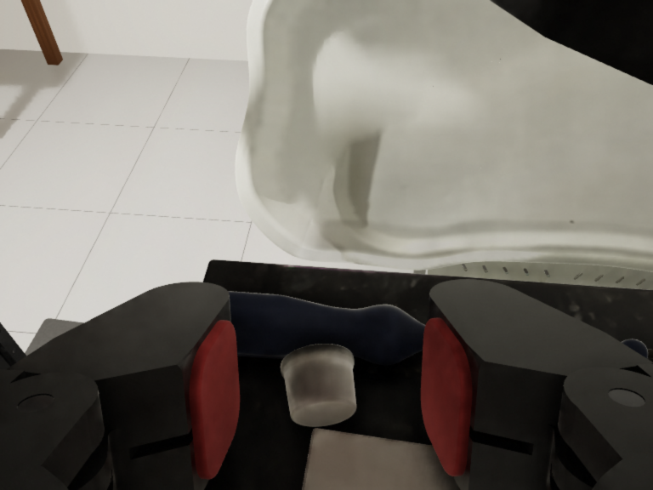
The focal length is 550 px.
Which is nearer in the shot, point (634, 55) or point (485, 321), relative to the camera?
point (634, 55)

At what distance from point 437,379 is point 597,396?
0.043 meters

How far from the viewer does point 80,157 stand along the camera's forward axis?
1.901m

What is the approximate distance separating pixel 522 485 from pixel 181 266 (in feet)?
4.992

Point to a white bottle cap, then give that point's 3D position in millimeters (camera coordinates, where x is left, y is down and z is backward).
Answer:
(310, 404), at (5, 47, -162)

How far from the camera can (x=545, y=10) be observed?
0.321 feet

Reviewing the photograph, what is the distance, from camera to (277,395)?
18.6 centimetres

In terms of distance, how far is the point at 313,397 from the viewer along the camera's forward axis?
0.533 feet

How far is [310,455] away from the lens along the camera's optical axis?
154mm

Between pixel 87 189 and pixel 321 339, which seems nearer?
pixel 321 339

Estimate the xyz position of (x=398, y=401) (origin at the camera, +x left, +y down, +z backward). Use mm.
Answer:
(-24, 53, -184)

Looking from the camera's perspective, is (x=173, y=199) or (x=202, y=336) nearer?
(x=202, y=336)

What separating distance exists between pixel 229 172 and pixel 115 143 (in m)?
0.458

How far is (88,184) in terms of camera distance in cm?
180.9

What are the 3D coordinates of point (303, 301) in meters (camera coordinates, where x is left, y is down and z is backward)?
(0.008, 0.020, -0.189)

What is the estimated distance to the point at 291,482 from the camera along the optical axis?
0.167m

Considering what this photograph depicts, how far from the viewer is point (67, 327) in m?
0.955

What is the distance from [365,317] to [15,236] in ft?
5.744
